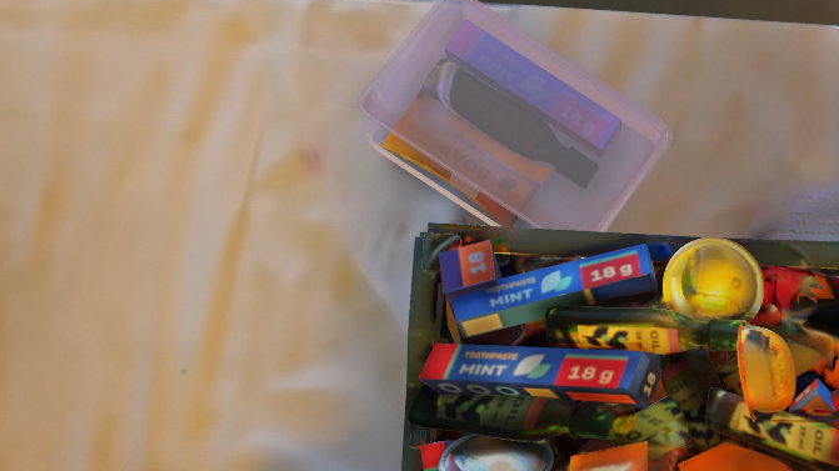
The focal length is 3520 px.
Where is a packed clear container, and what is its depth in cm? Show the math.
Position in the image: (439, 105)
Endpoints: (392, 53), (624, 204)
Span in the image = sqrt((624 - 392)**2 + (204 - 53)**2) = 277 px
Physical span ~ 16.6 cm
Depth = focal length * physical span / span in the image = 3520 * 16.6 / 277 = 210.9 cm
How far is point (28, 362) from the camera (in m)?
2.172
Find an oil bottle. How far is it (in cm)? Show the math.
Position in the image: (825, 452)
Endpoints: (767, 450), (781, 411)
Span in the image = sqrt((781 - 767)**2 + (450 - 411)**2) = 41 px
Physical span ~ 2.2 cm
Depth = focal length * physical span / span in the image = 3520 * 2.2 / 41 = 188.9 cm
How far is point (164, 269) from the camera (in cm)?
217.6
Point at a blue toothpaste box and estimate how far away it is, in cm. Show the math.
Position in the image: (510, 372)
Endpoints: (424, 366), (658, 380)
Span in the image = sqrt((658 - 424)**2 + (380 - 366)**2) = 234 px
Physical span ~ 12.9 cm
Depth = focal length * physical span / span in the image = 3520 * 12.9 / 234 = 194.1 cm
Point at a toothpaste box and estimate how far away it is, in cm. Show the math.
Position in the image: (587, 276)
Endpoints: (455, 315), (652, 265)
Span in the image = sqrt((652 - 455)**2 + (315 - 265)**2) = 203 px
Physical span ~ 11.0 cm
Depth = focal length * physical span / span in the image = 3520 * 11.0 / 203 = 190.7 cm
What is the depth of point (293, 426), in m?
2.151
